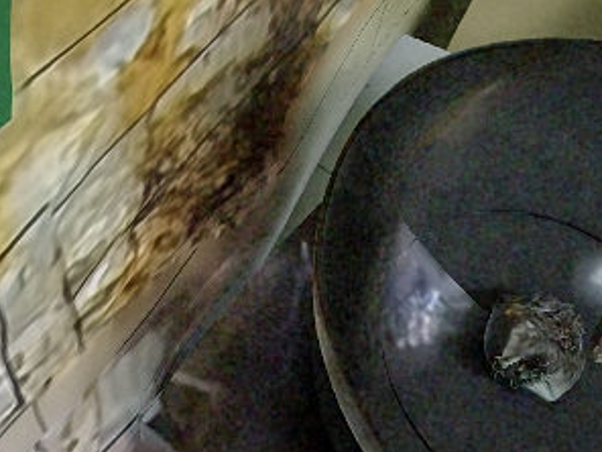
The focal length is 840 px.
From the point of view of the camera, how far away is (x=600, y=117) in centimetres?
53.0

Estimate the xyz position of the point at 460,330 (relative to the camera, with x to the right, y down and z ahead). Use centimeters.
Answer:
(8.9, 5.9, 50.1)

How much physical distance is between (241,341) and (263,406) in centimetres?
4.0

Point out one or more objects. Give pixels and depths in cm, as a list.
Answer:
- steel wool scourer (525, 334): 43.6 cm

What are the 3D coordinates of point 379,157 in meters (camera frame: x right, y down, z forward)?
(0.043, -0.039, 0.486)

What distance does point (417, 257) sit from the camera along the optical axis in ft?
1.646

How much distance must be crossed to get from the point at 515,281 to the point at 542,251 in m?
0.026

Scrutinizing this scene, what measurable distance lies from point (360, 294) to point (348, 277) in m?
0.012

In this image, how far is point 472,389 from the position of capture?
485 mm

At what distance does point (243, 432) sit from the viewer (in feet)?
1.546

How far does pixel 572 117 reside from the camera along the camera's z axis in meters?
0.531

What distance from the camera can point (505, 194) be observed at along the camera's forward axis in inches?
20.99

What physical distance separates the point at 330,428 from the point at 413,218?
0.129 m

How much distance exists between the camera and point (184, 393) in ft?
1.561

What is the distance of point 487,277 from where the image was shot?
0.521 metres
